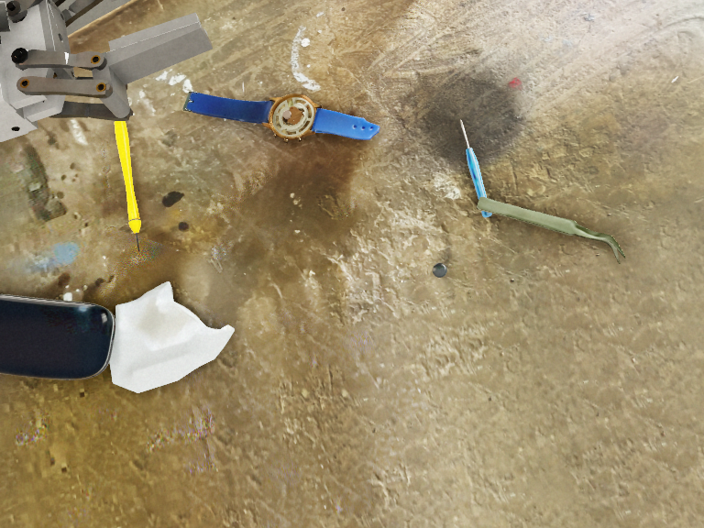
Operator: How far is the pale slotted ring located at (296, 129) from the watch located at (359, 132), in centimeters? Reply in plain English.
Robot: Just about 5.1 cm.
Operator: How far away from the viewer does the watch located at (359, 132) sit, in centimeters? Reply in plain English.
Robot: It's roughly 59.8 cm from the lens.
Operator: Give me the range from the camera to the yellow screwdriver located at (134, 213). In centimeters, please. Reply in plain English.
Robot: Somewhere near 61.3 cm.
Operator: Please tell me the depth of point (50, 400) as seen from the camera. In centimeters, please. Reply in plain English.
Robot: It's roughly 59.1 cm from the lens.
